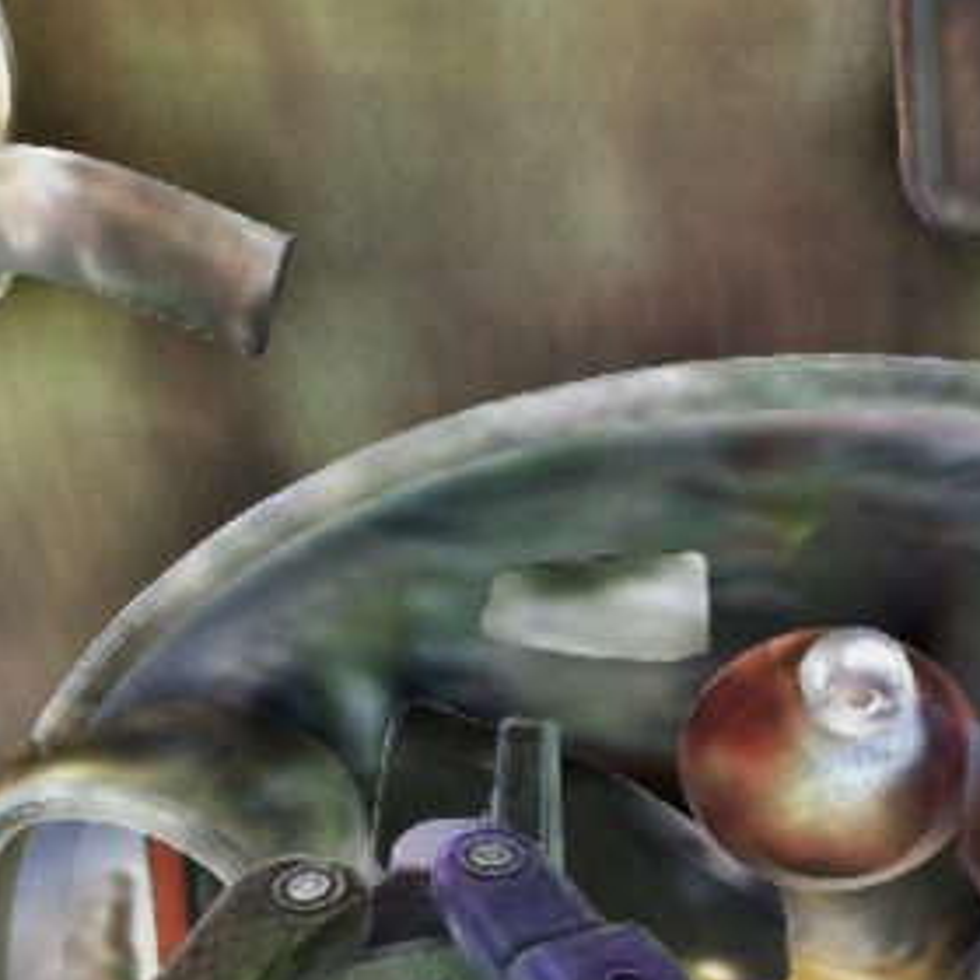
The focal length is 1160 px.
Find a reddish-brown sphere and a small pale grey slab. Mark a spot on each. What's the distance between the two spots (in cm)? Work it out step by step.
Reddish-brown sphere: at (831, 715), depth ≈ 16.2 cm
Small pale grey slab: at (635, 617), depth ≈ 18.8 cm
Offset across the image ≈ 2.8 cm
Depth offset = 18.8 − 16.2 = 2.6 cm
Straight-line distance = √(offset across the image² + depth offset²) = √(2.8² + 2.6²) = 3.8 cm
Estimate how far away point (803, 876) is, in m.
0.18
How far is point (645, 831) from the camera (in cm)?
19.6
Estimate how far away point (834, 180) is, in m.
0.17
